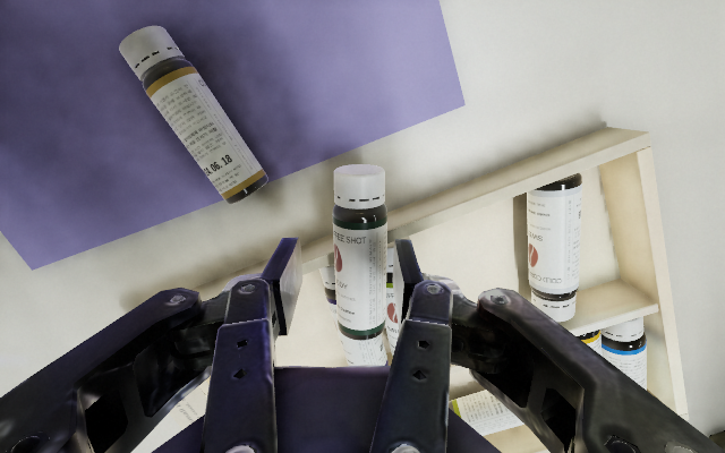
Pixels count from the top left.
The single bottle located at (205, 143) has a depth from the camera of 15.7 centimeters.
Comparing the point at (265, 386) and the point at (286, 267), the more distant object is the point at (286, 267).
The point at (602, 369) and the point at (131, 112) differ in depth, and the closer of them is the point at (602, 369).
